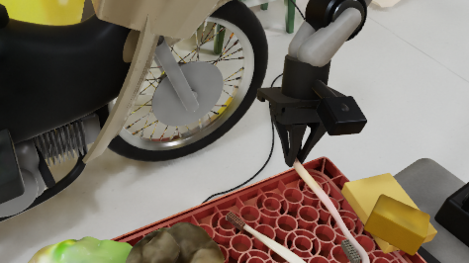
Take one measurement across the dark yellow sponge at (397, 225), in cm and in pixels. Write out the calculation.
Real size: about 5.3 cm
Edges: (389, 243), (408, 205)
Size in pixels = sqrt((408 - 389)^2 + (243 - 205)^2) = 42 px
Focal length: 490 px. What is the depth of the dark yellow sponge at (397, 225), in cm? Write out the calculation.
Distance from the camera = focal length * real size / size in pixels = 490 * 5.3 / 42 = 61.8 cm
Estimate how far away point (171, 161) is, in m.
1.58
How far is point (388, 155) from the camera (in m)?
1.63
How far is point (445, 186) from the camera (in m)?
1.27
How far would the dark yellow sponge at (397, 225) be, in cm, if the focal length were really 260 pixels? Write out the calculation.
Distance from the camera = focal length * real size / size in pixels = 260 * 5.3 / 42 = 32.8 cm
